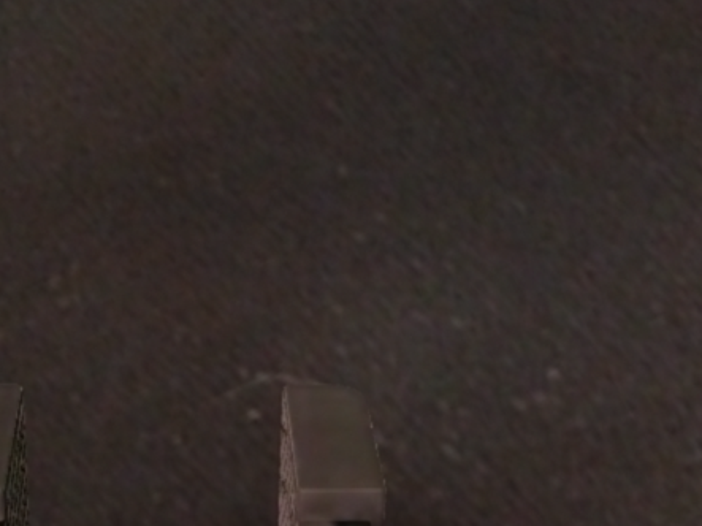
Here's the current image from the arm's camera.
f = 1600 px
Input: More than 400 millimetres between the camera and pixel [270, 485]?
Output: nope
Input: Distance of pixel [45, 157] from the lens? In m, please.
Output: Roughly 0.228 metres from the viewpoint.
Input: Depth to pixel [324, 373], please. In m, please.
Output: Maybe 0.220 metres.
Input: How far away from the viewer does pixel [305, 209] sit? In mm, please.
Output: Somewhere near 229 millimetres.
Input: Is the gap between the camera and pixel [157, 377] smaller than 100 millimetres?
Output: nope
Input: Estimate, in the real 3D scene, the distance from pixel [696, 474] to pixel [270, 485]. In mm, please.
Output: My estimate is 56 millimetres.
